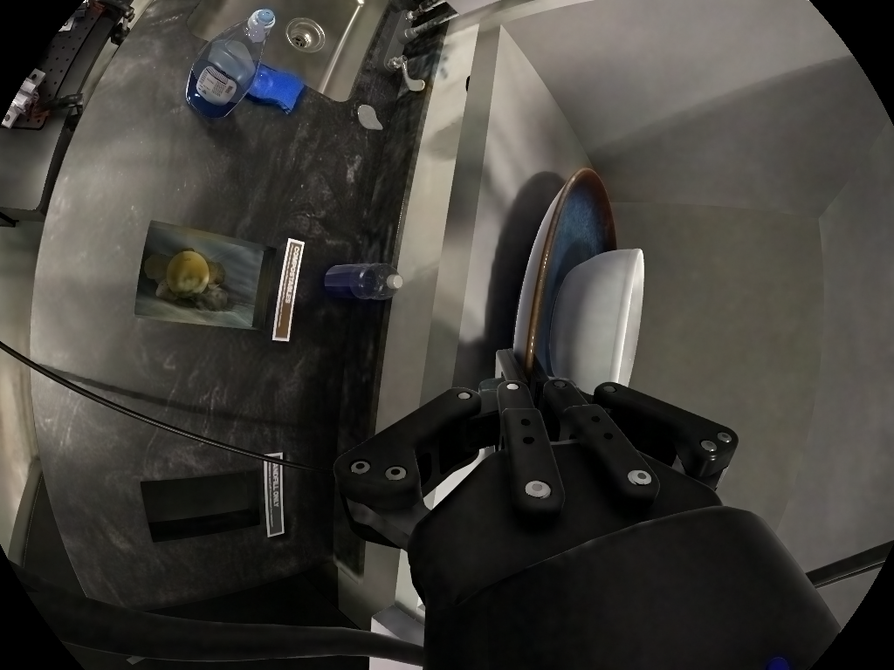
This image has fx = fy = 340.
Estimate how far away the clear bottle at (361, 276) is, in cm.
57.3
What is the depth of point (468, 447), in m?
0.12
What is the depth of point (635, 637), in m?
0.02
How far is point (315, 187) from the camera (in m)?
0.57
